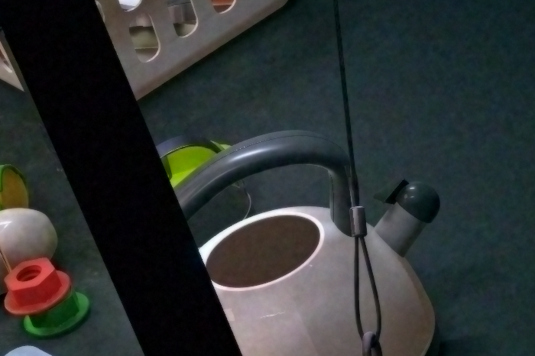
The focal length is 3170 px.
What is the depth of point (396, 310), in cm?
138.6
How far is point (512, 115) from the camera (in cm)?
156.1
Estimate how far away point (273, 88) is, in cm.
166.5
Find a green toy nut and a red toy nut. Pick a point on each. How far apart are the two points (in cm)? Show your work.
Green toy nut: at (68, 307), depth ≈ 153.8 cm
Red toy nut: at (41, 283), depth ≈ 153.0 cm
Difference in the image plane ≈ 1.7 cm
Depth difference = 153.8 − 153.0 = 0.8 cm
Total distance = √(difference in the image plane² + depth difference²) = √(1.7² + 0.8²) = 1.9 cm
